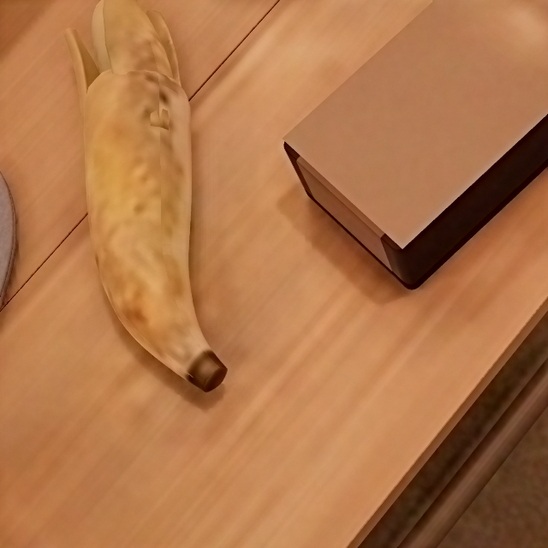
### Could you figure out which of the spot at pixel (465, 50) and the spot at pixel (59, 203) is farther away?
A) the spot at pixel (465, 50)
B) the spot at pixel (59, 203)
B

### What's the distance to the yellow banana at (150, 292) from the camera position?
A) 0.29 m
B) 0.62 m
A

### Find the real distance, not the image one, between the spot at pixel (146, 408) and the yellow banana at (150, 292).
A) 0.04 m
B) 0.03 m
A

